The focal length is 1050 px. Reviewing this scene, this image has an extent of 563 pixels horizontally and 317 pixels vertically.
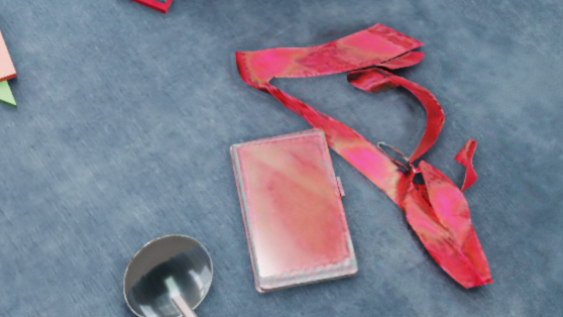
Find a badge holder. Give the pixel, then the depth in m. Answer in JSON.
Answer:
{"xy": [284, 193], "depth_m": 0.862}

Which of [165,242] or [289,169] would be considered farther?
[289,169]

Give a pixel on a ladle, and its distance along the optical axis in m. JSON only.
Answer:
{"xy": [162, 289], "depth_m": 0.827}

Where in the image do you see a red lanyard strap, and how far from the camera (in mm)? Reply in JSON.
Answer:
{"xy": [450, 214], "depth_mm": 850}

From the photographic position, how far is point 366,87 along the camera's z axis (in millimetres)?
913

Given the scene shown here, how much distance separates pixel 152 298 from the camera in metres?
0.821

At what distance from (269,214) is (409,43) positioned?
203 millimetres

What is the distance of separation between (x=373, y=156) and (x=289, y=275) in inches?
5.05

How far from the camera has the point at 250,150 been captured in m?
0.874

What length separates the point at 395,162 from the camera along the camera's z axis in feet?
2.914

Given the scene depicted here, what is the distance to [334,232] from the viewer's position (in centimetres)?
85.2

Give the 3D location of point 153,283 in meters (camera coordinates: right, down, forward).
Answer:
(-0.098, 0.096, 0.823)

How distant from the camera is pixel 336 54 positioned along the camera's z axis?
0.921 metres

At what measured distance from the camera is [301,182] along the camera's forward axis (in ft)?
2.844

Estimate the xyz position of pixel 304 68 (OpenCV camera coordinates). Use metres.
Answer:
(0.020, -0.078, 0.916)

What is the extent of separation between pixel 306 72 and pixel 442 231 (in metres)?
0.183

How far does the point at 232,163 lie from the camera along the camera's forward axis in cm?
87.5

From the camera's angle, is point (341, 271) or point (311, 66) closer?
point (341, 271)

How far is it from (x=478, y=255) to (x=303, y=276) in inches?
5.55
